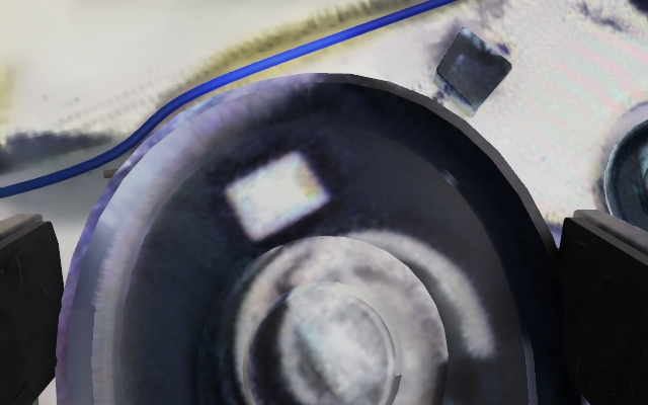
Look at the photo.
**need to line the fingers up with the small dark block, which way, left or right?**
Right

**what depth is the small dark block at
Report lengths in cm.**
20.8 cm

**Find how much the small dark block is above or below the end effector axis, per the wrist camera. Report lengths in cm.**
2.5 cm up

